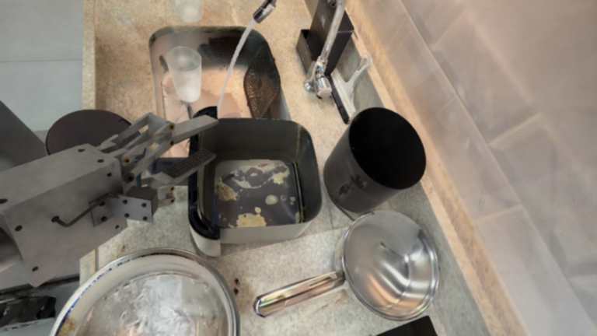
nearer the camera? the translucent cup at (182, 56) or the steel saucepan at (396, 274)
steel saucepan
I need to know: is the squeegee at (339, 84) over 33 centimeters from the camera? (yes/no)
yes
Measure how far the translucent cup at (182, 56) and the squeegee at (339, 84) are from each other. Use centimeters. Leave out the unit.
41.6
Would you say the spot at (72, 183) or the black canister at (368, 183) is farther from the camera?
black canister at (368, 183)
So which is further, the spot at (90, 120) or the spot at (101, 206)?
spot at (90, 120)
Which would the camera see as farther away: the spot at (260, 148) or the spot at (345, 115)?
spot at (345, 115)
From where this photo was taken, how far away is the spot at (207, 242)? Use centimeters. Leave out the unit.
41.8
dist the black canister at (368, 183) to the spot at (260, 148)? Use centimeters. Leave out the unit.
24.7
